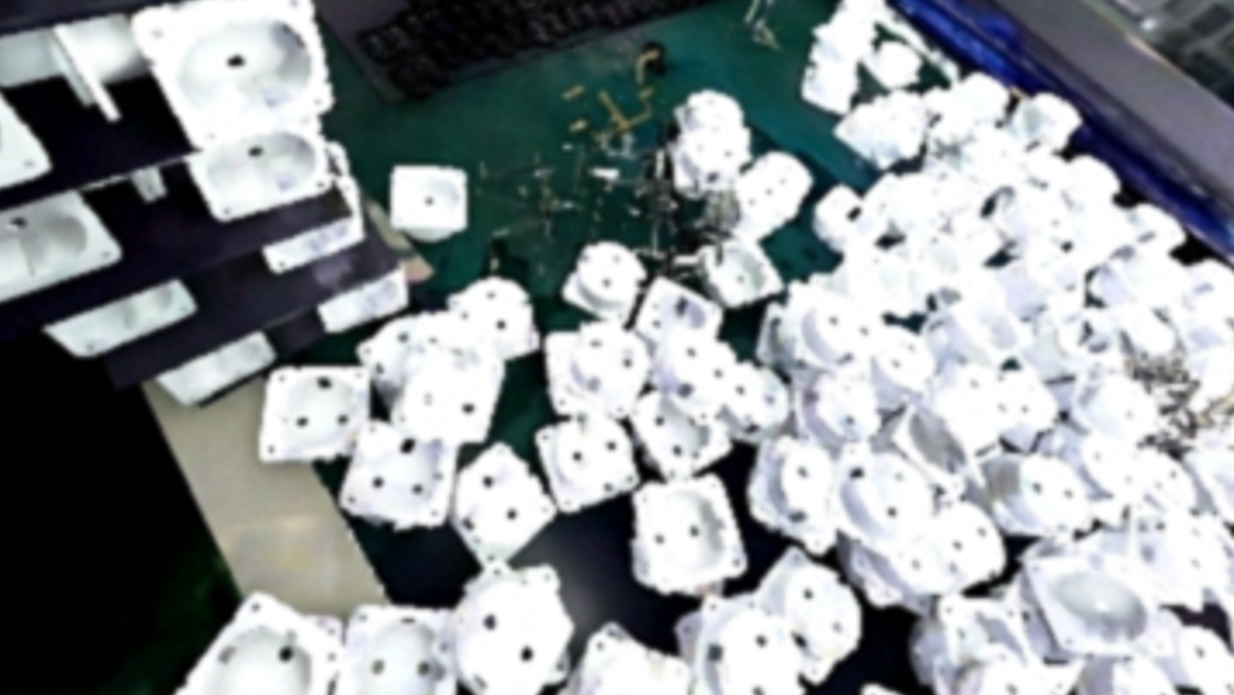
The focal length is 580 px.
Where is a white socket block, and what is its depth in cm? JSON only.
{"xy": [492, 530], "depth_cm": 27.2}
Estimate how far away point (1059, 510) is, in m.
0.320
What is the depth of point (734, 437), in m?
0.340
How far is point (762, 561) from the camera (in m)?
0.309
